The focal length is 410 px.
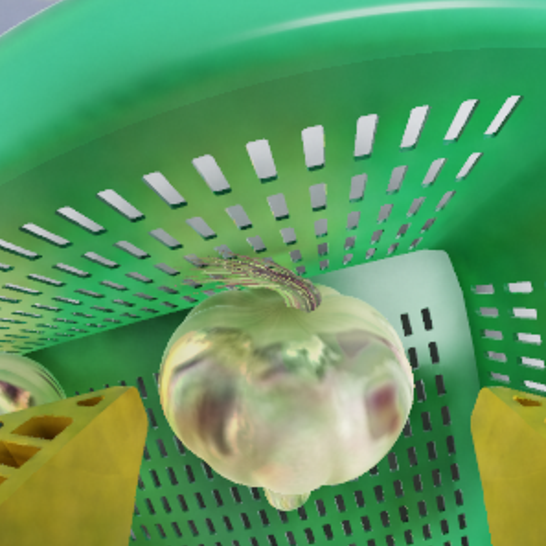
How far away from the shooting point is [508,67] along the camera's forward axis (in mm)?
39

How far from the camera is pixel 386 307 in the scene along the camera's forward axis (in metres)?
0.133

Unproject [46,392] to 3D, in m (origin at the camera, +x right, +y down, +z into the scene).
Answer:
(-0.076, 0.037, 0.119)

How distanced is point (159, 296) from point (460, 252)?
0.095 m

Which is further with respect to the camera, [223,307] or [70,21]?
[223,307]

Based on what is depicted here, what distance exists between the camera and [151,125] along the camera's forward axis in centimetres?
4.1

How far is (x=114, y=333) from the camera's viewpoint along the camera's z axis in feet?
0.469

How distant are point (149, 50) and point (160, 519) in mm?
162

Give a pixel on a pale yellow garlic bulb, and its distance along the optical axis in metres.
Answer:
(313, 359), 0.080 metres

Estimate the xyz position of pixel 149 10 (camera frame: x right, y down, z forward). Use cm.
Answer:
(-1.3, -2.6, 3.4)

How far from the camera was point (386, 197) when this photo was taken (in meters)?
0.078

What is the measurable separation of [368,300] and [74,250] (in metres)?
0.095

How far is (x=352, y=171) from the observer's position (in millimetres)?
64

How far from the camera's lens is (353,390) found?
0.080 metres

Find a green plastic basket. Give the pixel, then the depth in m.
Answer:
(322,15), 0.033 m

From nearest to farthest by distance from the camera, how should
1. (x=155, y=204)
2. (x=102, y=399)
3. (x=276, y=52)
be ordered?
(x=276, y=52) < (x=155, y=204) < (x=102, y=399)

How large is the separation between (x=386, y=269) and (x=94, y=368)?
4.42 inches

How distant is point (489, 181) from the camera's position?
0.077m

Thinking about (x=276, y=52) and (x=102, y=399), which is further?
(x=102, y=399)
